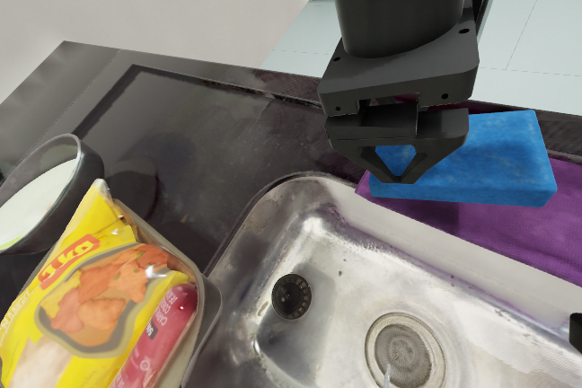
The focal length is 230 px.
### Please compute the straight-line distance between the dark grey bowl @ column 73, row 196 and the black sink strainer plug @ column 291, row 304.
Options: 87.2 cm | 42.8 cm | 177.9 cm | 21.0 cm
42.8 cm

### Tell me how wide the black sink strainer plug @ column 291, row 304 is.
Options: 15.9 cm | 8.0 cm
8.0 cm

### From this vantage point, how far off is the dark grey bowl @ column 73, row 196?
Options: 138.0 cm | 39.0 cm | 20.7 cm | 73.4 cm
39.0 cm

